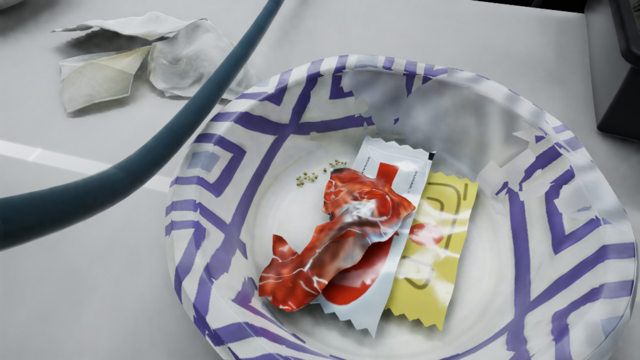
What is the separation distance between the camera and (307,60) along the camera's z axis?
23.8 centimetres

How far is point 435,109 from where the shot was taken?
171 mm

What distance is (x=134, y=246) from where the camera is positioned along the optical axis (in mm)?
152

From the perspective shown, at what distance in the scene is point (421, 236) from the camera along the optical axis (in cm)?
14.8

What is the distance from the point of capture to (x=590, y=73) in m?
0.22

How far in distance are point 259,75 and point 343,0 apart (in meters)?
0.11

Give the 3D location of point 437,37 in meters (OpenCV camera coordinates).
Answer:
(0.080, -0.097, 0.256)

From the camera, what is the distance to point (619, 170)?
179mm

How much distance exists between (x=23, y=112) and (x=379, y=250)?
0.673 ft

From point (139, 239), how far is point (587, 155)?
174 millimetres

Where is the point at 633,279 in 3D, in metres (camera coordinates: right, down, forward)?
(0.087, 0.028, 0.105)

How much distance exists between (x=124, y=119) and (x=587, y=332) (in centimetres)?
21.5

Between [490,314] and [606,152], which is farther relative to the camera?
[606,152]

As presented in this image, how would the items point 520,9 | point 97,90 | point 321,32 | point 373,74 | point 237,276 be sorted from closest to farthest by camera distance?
point 237,276 → point 373,74 → point 97,90 → point 321,32 → point 520,9

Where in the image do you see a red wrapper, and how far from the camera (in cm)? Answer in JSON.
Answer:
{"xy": [349, 194], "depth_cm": 15.2}

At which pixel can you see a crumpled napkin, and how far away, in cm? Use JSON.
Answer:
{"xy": [200, 47], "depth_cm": 21.5}

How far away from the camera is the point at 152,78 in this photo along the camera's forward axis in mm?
214

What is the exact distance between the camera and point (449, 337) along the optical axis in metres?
0.13
